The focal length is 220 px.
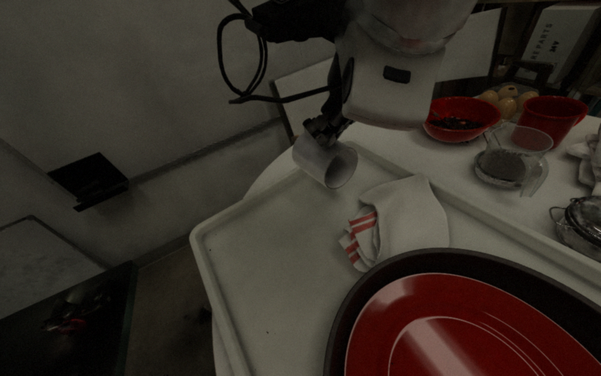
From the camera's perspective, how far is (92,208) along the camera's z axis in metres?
1.04

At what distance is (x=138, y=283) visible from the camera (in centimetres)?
128.2

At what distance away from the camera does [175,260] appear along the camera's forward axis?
1344 mm

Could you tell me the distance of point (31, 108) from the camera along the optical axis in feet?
2.51

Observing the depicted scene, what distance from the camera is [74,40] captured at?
2.362ft

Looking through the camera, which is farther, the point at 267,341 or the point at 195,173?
the point at 195,173

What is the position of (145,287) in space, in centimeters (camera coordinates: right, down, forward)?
(-87.2, 56.1, 125.2)

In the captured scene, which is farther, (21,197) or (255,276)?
(21,197)

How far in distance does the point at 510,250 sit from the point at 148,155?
1.24 metres

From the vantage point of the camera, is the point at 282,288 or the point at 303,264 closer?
the point at 282,288

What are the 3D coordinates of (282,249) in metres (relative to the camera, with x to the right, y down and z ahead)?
(-0.034, 0.116, 0.417)

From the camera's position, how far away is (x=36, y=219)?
0.95 metres

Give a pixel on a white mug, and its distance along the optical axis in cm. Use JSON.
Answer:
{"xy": [338, 162], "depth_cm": 44.1}

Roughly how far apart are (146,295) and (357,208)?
1.34 meters

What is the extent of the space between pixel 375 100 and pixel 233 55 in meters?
0.98

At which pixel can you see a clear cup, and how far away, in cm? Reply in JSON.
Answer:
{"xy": [502, 150], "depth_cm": 37.6}

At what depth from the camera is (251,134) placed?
118.6 centimetres

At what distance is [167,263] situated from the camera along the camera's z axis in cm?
134.0

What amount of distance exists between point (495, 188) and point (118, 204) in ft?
4.66
